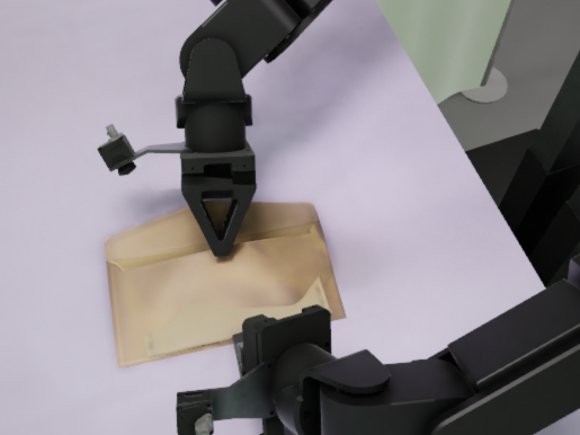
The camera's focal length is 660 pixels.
What depth would a depth sensor at the camera report for the brown paper envelope at 137,263?
roughly 0.656 m
what depth is the spot at pixel 279,394 at
roughly 0.486 m
camera to the spot at pixel 387,106 distance pls
roughly 0.765 m
Estimate how far from the lens the spot at pixel 315,358 is.
roughly 0.496 m
Determine the distance from the brown paper envelope at 137,263 to the spot at pixel 50,319.
roughly 0.096 m
Find the distance between the spot at pixel 50,319 and the camera.
roughly 0.633 m
The spot at pixel 279,394 is how far from the spot at pixel 116,362?
roughly 0.196 m
Tell me the distance from the viewpoint to the spot at pixel 551,49.
roughly 1.829 m
